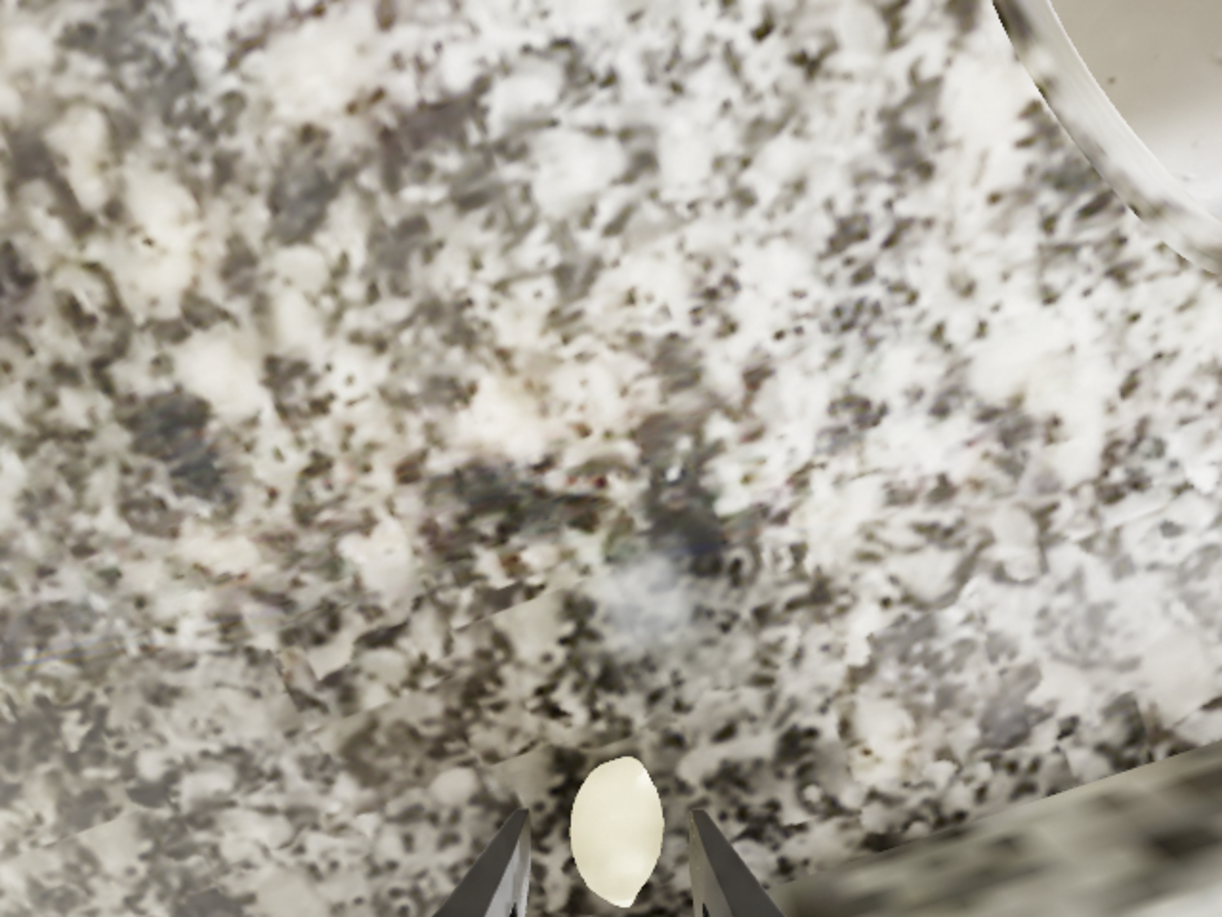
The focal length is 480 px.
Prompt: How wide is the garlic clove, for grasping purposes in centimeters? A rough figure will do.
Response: 2

